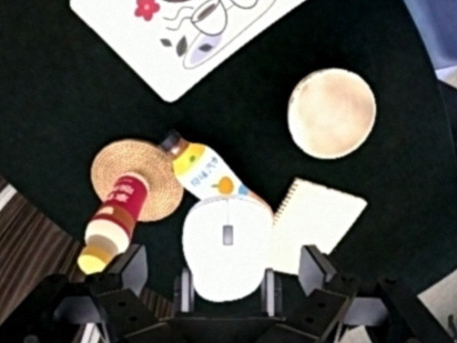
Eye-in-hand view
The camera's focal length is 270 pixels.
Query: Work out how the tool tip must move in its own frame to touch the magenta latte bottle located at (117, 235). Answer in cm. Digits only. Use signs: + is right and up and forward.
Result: -12.4, -4.6, +14.5
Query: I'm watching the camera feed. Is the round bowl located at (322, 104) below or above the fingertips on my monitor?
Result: above
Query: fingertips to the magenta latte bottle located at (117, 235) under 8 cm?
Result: no
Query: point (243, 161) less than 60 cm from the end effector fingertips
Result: yes
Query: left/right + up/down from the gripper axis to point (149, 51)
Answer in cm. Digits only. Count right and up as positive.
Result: -9.6, +18.0
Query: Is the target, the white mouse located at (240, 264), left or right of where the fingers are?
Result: right
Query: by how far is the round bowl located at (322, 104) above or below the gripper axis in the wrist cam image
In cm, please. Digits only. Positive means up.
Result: +11.5
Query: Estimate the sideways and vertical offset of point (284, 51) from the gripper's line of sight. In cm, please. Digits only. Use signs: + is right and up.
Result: +7.8, +18.0
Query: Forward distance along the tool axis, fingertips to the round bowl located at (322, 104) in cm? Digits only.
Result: 22.4
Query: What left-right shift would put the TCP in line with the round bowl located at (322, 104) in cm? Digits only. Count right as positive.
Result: +13.6
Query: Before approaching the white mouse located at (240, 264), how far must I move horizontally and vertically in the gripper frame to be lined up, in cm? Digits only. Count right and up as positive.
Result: +1.2, -1.7
